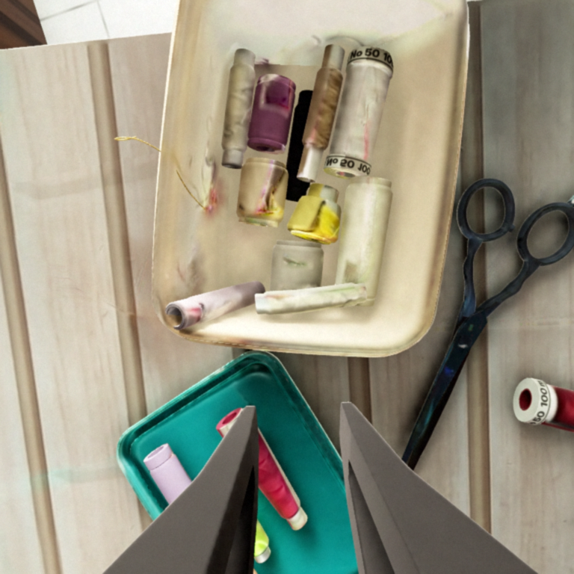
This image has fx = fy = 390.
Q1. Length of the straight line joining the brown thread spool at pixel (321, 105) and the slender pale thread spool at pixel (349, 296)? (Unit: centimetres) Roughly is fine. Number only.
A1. 8

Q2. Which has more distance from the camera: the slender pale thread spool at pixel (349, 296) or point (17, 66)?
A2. point (17, 66)

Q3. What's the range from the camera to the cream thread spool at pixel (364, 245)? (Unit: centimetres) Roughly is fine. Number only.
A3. 16

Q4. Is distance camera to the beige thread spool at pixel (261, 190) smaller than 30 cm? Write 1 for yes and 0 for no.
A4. 1

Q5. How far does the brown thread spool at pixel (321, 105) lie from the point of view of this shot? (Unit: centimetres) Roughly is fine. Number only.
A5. 16

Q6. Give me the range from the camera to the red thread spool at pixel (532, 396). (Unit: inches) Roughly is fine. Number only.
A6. 7

